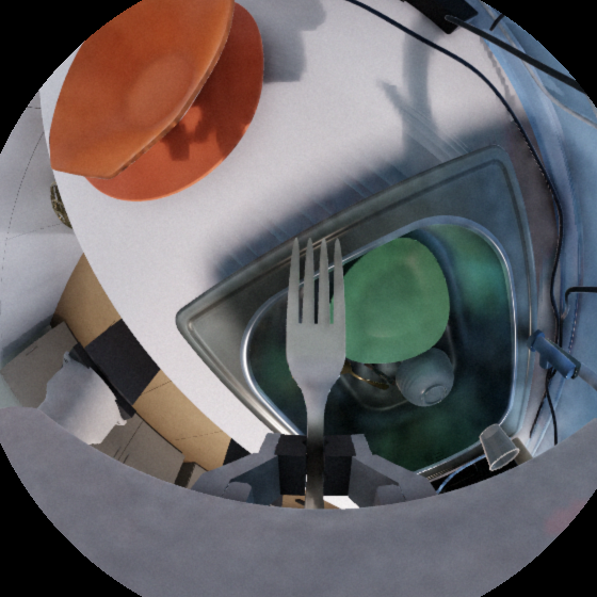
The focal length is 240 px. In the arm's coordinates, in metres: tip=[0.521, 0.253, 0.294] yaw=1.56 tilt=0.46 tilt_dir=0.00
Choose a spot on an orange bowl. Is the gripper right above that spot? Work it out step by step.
Orange bowl: pixel (158, 94)
Going straight down, the gripper lands at: (318, 260)
Gap right in the image ≈ -0.145 m
Gap up in the image ≈ 0.208 m
Image right, in the arm's axes = (cos(yaw), sin(yaw)) = (cos(1.56), sin(1.56)) = (0.011, 1.000)
Image up, in the arm's axes = (-sin(yaw), cos(yaw)) = (-1.000, 0.011)
Move = gap right × image right + gap up × image up = -0.145 × (0.011, 1.000) + 0.208 × (-1.000, 0.011) = (-0.210, -0.143) m
Goal = tip + move = (0.521, 0.253) + (-0.210, -0.143) = (0.311, 0.110) m
Distance to move = √((-0.210)² + (-0.143)²) = 0.254 m
Lined up (within 0.02 m)? 0.254 ≥ 0.02, so no
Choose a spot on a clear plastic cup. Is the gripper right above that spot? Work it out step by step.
Clear plastic cup: pixel (496, 448)
Going straight down, the gripper lands at: (318, 260)
Gap right in the image ≈ 0.321 m
Gap up in the image ≈ -0.263 m
Image right, in the arm's axes = (cos(yaw), sin(yaw)) = (cos(1.56), sin(1.56)) = (0.011, 1.000)
Image up, in the arm's axes = (-sin(yaw), cos(yaw)) = (-1.000, 0.011)
Move = gap right × image right + gap up × image up = 0.321 × (0.011, 1.000) + (-0.263) × (-1.000, 0.011) = (0.267, 0.318) m
Goal = tip + move = (0.521, 0.253) + (0.267, 0.318) = (0.788, 0.571) m
Distance to move = √(0.267² + 0.318²) = 0.415 m
Lined up (within 0.02 m)? 0.415 ≥ 0.02, so no
